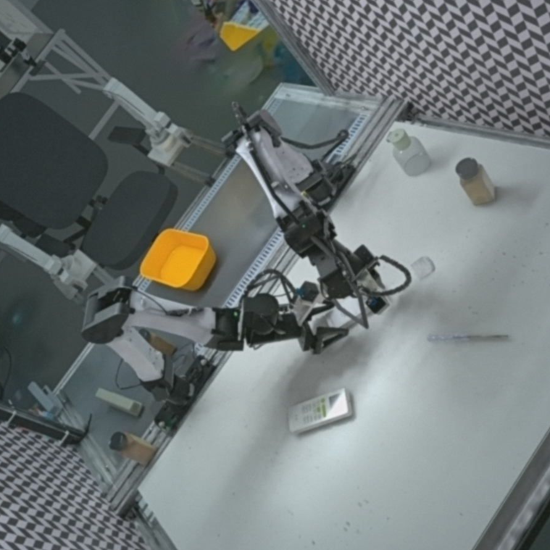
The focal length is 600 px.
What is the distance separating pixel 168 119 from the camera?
1.841 metres

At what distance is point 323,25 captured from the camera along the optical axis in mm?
1456

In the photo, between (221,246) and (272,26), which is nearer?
(272,26)

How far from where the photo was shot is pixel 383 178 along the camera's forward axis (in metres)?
1.440

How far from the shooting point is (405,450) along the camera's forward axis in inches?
42.42

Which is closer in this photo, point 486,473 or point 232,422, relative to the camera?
point 486,473

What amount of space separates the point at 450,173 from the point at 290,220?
0.455 m

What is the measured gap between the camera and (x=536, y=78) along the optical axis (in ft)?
3.774

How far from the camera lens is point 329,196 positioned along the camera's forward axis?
1490 millimetres

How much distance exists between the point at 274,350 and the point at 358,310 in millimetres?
229

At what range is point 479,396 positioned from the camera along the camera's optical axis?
41.25 inches

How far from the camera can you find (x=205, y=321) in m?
1.196

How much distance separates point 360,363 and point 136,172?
75.51 inches

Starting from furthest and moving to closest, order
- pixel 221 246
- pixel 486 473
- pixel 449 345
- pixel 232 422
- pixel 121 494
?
pixel 221 246
pixel 121 494
pixel 232 422
pixel 449 345
pixel 486 473

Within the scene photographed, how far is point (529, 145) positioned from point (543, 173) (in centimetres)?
10.1

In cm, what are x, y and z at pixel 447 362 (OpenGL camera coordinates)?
(31.8, -16.1, -111.3)

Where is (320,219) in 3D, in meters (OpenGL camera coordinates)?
(0.079, 0.098, -1.055)
